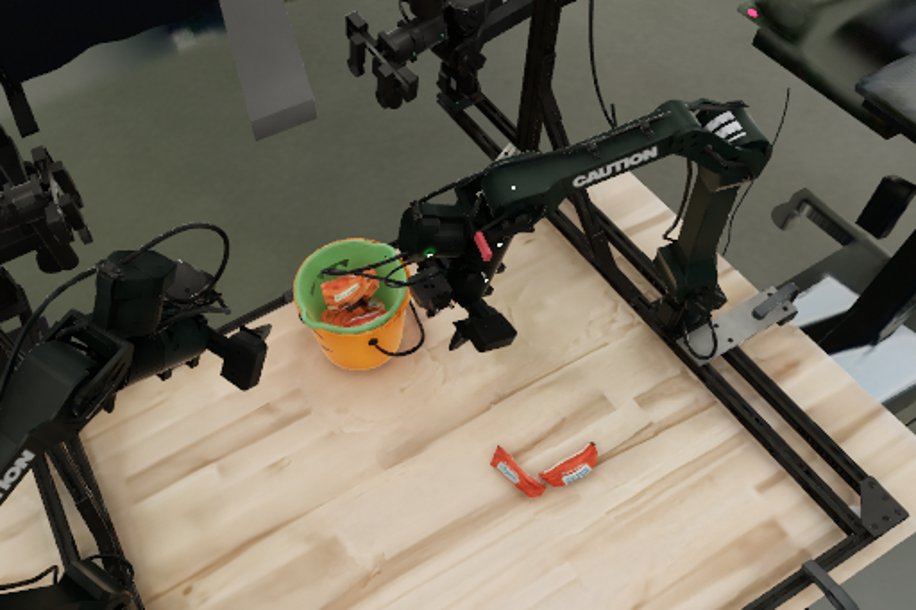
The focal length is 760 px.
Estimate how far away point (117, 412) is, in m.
1.20
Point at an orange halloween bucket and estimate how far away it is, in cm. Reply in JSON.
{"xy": [380, 342], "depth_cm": 111.6}
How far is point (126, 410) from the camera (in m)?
1.20
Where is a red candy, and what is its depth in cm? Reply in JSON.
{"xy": [559, 471], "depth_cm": 104.7}
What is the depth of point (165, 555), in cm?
105.7
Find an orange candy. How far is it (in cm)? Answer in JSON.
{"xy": [349, 292], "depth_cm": 114.2}
